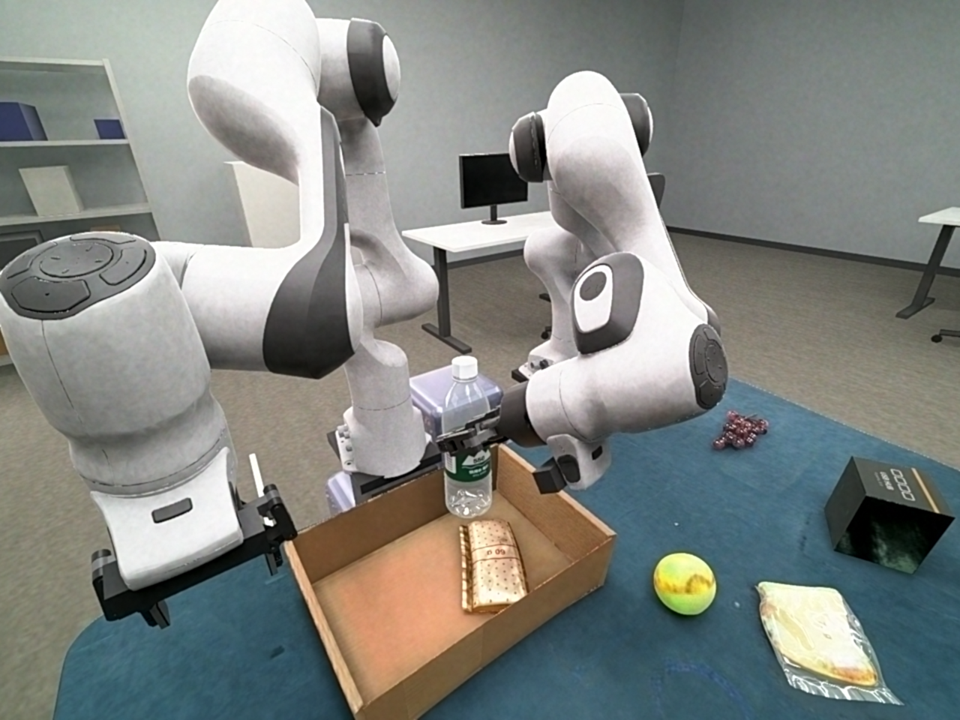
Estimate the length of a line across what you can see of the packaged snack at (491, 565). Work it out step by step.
Actual size ≈ 9.2 cm
Edges: (462, 566), (524, 564)
Size in pixels = sqrt((524 - 462)^2 + (566 - 564)^2) = 62 px
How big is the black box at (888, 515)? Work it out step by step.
Actual size ≈ 15.1 cm
Edges: (874, 563), (903, 466)
Size in pixels = sqrt((903 - 874)^2 + (563 - 466)^2) = 101 px
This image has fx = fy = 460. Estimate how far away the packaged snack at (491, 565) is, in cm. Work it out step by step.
Depth = focal length * actual size / size in pixels = 460 * 9.2 / 62 = 68.3 cm
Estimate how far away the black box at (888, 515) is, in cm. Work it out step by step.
Depth = focal length * actual size / size in pixels = 460 * 15.1 / 101 = 68.8 cm
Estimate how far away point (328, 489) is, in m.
1.415
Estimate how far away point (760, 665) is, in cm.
56.1
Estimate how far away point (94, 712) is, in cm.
53.3
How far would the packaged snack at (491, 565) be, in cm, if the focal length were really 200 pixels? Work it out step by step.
Depth = focal length * actual size / size in pixels = 200 * 9.2 / 62 = 29.7 cm
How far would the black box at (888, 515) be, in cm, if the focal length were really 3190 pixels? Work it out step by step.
Depth = focal length * actual size / size in pixels = 3190 * 15.1 / 101 = 476.9 cm
